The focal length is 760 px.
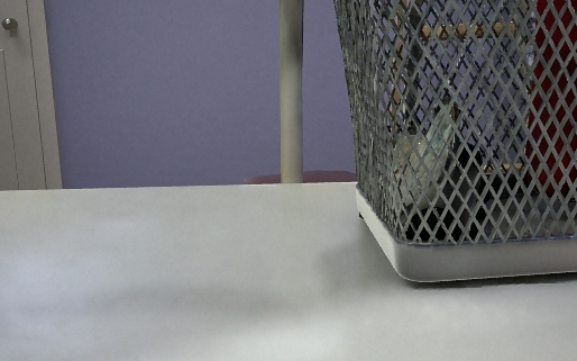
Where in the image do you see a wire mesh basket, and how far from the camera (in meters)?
(510,238), 0.137 meters

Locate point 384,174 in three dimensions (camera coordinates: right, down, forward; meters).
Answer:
(0.019, -0.001, 0.148)

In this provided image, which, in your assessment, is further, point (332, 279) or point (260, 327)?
point (332, 279)

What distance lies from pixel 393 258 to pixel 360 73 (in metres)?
0.04

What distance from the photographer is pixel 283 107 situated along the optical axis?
0.66 metres

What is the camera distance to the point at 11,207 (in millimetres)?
238

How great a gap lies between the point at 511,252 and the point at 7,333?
3.52 inches

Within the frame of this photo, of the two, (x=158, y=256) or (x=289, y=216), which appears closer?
(x=158, y=256)

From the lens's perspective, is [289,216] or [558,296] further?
[289,216]

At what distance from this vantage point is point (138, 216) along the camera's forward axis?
0.708 ft

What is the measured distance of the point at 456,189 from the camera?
0.13m

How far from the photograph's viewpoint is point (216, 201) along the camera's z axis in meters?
0.23

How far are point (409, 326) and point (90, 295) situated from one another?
0.06 meters

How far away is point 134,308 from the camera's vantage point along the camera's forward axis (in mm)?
137

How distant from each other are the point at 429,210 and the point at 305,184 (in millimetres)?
120

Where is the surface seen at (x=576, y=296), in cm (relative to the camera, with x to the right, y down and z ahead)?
(5.1, 2.0, 13.1)

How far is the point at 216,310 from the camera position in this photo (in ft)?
0.44

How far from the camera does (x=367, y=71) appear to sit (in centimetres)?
14.5
